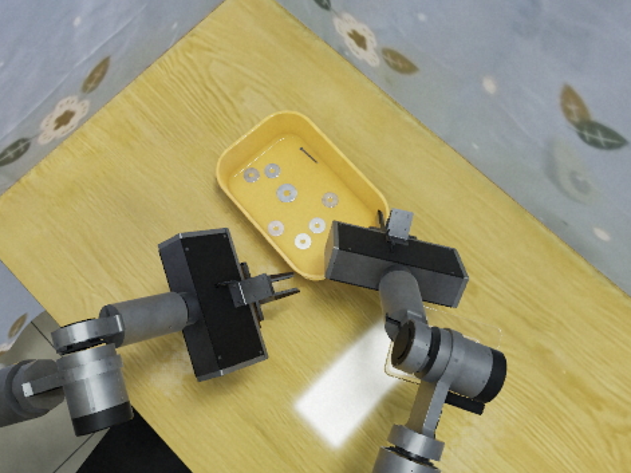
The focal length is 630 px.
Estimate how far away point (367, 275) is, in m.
0.728
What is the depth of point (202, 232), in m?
0.710
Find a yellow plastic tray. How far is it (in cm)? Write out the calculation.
Pixel: (280, 146)
Edges: (258, 228), (342, 153)
Size in pixels = √((342 − 258)² + (228 − 153)²) = 113 px
Real size ≈ 16.4 cm
Depth = focal length × real size / size in pixels = 630 × 16.4 / 113 = 91.4 cm
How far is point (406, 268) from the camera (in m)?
0.717
